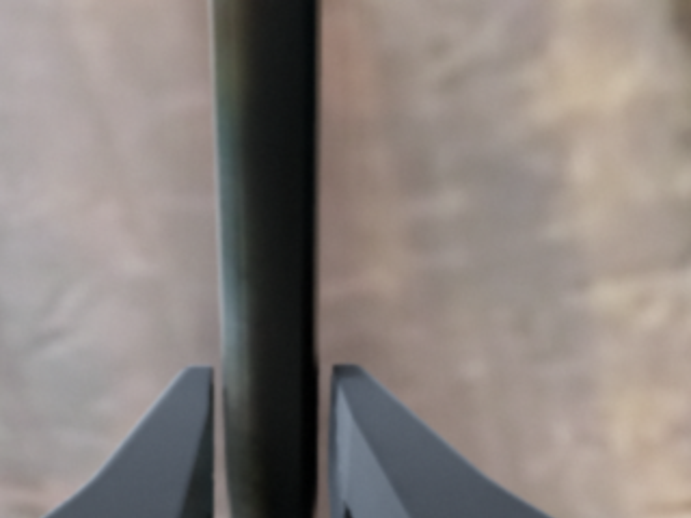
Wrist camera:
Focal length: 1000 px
From where the picture was taken, the spot at x=238, y=42 is about 0.080 m away.
The spot at x=288, y=253 is at a depth of 0.091 m.
The spot at x=288, y=39 lies at roughly 0.081 m from the camera.
Looking through the camera, the spot at x=102, y=493 is about 0.069 m away.
The z-distance from the camera to the spot at x=296, y=212 is 0.089 m.
Straight-line distance, the spot at x=238, y=42 to the spot at x=281, y=365: 0.033 m.
